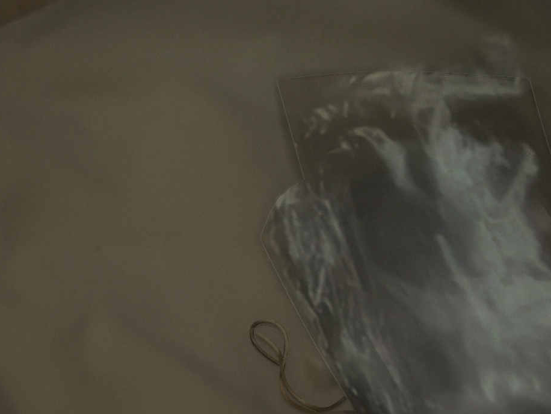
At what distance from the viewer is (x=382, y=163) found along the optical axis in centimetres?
63.9

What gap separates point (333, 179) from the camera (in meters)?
0.64

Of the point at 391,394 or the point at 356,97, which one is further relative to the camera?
the point at 356,97

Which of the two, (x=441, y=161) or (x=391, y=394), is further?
(x=441, y=161)

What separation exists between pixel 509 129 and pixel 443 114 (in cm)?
2.9

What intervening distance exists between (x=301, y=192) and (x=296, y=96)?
0.05m

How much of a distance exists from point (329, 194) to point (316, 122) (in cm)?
3.5

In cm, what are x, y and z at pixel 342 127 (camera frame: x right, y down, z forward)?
(2.9, -3.4, 64.7)

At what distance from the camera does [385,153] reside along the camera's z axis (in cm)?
64.1

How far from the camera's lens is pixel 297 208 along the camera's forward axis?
63.4 cm

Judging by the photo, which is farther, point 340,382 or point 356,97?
point 356,97

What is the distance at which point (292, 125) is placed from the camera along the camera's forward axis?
2.142ft

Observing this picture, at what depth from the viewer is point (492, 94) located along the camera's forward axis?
25.51 inches

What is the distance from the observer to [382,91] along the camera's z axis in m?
0.65

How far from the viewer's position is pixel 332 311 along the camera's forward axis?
2.014 ft

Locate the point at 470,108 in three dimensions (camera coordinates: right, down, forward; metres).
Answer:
(0.083, -0.042, 0.646)

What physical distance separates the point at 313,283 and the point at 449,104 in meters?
0.10
